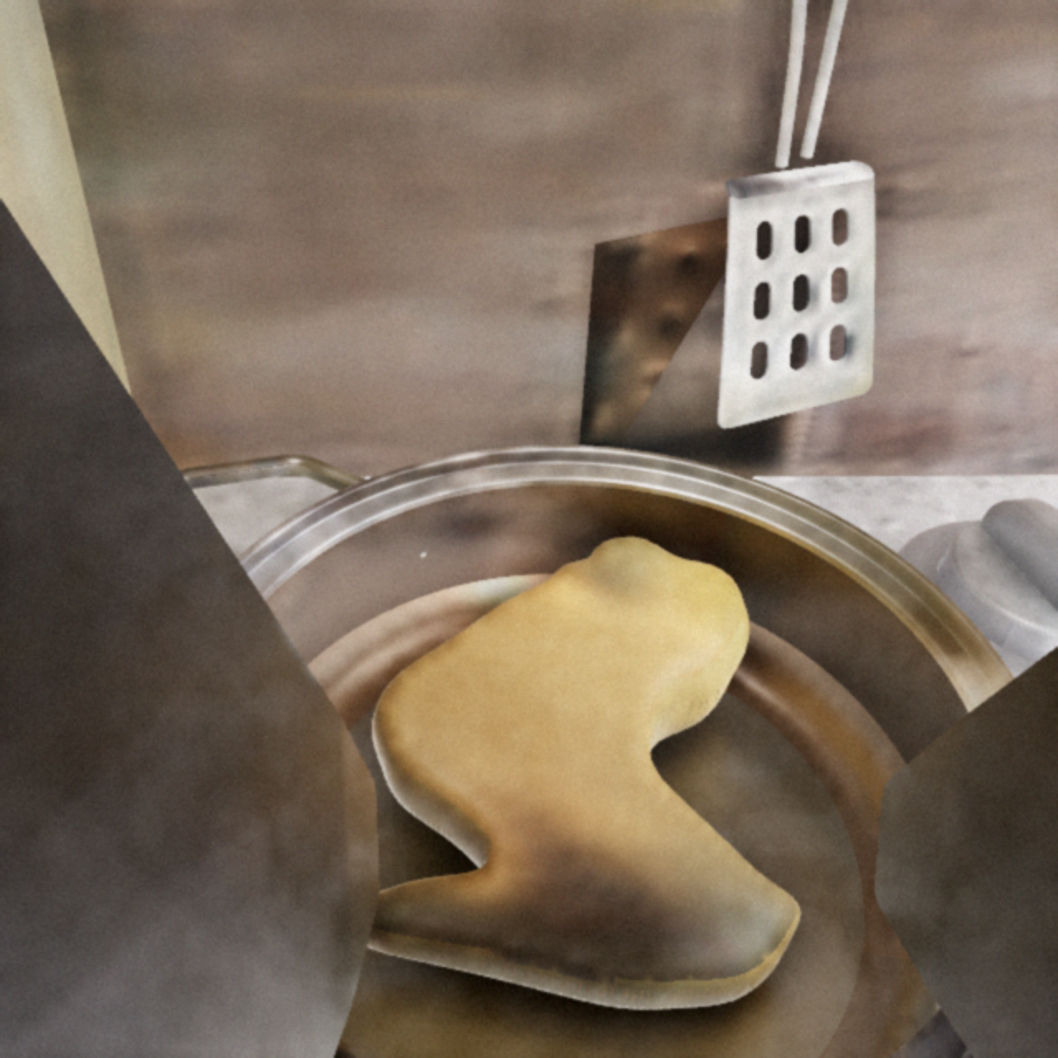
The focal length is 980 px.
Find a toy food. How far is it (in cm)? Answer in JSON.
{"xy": [539, 734], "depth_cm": 11.7}
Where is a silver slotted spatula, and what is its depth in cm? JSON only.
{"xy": [784, 386], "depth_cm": 18.2}
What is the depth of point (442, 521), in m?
0.142
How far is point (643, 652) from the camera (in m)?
0.126
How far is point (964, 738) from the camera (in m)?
0.072
